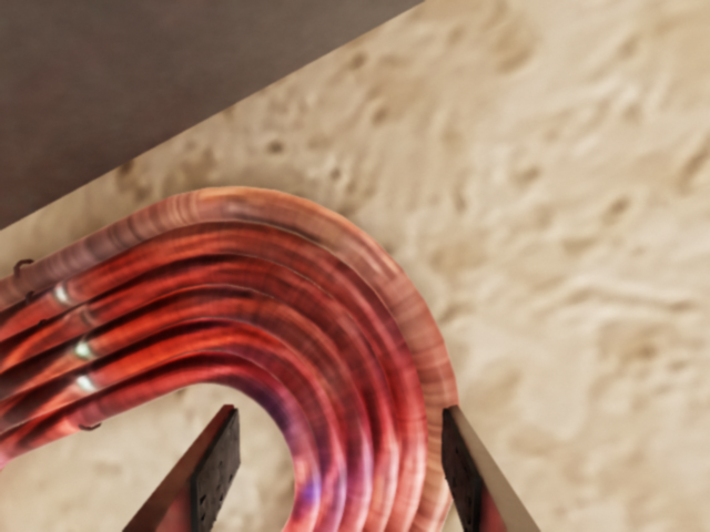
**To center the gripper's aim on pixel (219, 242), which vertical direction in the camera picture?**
Looks like up.

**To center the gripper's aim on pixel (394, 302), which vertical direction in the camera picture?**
Looks like up.

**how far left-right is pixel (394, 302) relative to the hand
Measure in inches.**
Close to 0.8 inches right.

